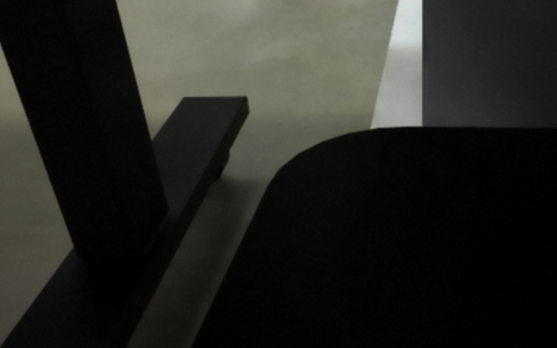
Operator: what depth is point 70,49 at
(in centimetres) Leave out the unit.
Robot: 47.9
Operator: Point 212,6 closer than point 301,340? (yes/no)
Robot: no
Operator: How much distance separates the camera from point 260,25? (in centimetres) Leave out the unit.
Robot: 143.2
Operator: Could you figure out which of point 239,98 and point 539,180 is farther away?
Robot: point 239,98
